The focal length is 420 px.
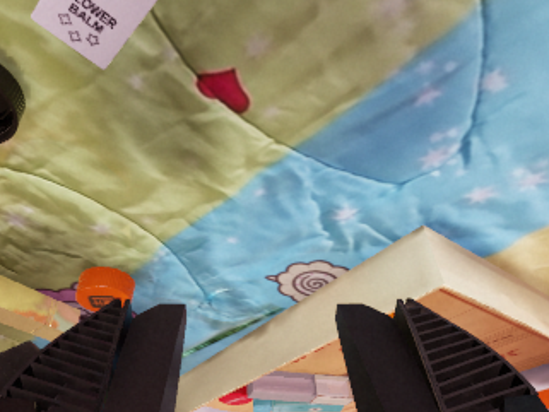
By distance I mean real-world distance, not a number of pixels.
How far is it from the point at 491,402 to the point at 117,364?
0.094 metres

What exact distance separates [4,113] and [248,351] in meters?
0.204

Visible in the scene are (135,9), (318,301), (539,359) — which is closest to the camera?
(135,9)

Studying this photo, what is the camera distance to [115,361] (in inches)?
4.21

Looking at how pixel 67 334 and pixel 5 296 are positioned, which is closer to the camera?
pixel 67 334

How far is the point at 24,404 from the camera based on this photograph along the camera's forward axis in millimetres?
91

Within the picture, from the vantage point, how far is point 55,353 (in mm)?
107

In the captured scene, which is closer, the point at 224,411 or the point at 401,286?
the point at 401,286

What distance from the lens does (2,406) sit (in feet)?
0.295

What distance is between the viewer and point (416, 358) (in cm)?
11.6

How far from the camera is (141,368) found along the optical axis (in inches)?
4.22

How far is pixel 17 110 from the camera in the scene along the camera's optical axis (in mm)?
136

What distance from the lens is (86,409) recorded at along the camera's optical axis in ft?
0.299

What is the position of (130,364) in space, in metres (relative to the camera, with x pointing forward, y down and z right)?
(0.108, 0.043, -0.039)

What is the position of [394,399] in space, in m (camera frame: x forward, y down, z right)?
(0.102, 0.047, 0.029)

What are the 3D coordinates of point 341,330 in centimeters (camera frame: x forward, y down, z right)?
(14.0, 4.2, 2.2)

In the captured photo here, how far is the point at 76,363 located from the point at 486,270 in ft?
0.669

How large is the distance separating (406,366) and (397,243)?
0.110 m

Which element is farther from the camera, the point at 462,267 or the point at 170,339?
the point at 462,267

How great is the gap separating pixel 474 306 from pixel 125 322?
22.6 cm

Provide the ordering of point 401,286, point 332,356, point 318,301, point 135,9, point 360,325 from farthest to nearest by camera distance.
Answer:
1. point 332,356
2. point 318,301
3. point 401,286
4. point 360,325
5. point 135,9

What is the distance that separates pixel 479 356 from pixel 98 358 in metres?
0.102

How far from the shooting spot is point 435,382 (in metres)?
0.105
